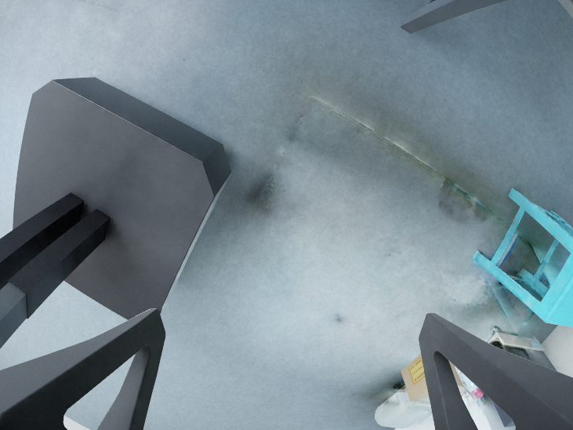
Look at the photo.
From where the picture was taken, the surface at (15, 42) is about 73.9 centimeters away.
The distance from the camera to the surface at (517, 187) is 93.5 centimeters.
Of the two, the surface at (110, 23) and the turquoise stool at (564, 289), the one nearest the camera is the turquoise stool at (564, 289).
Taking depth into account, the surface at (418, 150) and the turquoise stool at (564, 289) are 63.2 centimeters apart.
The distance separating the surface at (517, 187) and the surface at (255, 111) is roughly 97.4 centimeters.
